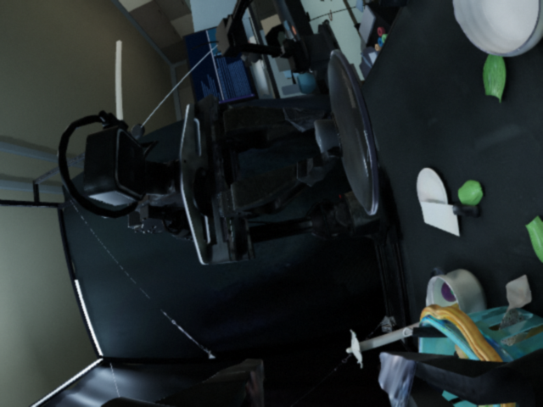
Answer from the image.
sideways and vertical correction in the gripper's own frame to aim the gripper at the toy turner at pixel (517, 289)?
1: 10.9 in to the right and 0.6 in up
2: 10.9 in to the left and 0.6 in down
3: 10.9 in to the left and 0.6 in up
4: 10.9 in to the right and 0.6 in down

4: 10.9 in to the right and 0.6 in down

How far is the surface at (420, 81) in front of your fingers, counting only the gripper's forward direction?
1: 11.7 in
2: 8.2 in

2: 8.2 in

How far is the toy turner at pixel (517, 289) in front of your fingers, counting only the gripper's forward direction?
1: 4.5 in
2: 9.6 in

1: 4.5 in

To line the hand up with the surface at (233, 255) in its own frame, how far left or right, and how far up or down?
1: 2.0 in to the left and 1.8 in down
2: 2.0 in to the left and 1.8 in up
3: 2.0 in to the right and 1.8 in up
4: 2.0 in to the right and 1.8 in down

2: 2.0 in to the left and 1.8 in up

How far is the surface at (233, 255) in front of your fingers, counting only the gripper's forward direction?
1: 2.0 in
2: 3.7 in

2: 3.7 in

